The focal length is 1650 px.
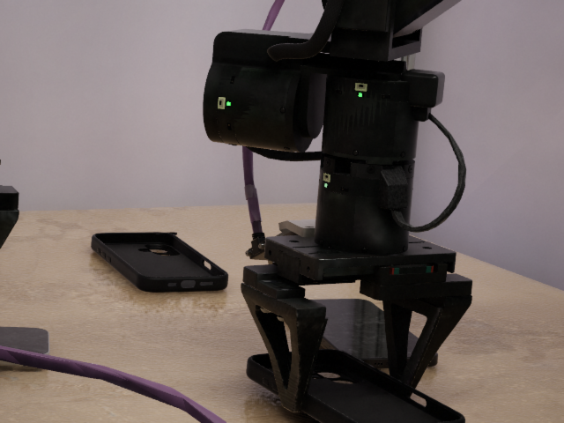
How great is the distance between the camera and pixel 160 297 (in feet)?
4.18

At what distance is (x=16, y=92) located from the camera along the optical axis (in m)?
1.52

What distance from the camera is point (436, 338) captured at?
102.0cm

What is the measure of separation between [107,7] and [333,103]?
24.51 inches

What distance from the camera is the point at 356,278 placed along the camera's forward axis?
994 mm

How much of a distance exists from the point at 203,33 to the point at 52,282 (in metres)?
0.41

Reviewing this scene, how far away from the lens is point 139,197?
1618mm

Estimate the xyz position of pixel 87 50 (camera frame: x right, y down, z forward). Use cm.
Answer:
(-18.3, -15.2, 155.2)

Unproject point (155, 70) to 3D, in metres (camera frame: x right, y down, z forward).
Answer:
(-0.123, -0.136, 1.596)

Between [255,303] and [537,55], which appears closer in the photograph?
[255,303]

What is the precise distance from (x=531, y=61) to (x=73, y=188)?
0.46m

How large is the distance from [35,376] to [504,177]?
0.69 meters

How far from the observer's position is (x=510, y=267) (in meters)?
1.61

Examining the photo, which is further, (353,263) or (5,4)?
(5,4)

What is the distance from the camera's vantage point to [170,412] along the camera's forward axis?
39.37 inches

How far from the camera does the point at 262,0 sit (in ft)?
5.39

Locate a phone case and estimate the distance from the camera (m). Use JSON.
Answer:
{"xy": [187, 270], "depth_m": 1.354}

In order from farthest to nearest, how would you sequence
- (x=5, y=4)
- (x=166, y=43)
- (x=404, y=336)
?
1. (x=166, y=43)
2. (x=5, y=4)
3. (x=404, y=336)
